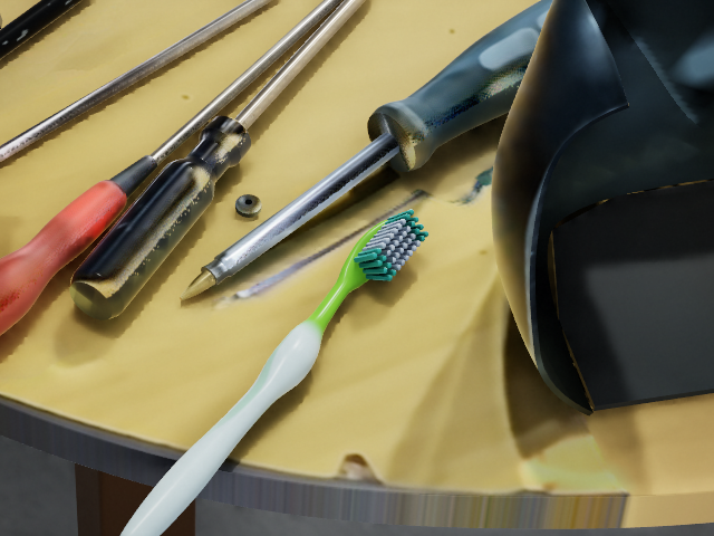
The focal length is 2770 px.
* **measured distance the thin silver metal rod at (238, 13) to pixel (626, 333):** 198mm.
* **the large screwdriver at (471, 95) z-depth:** 971mm.
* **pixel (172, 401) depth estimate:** 907mm.
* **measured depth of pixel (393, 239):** 939mm.
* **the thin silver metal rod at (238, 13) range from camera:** 1019mm.
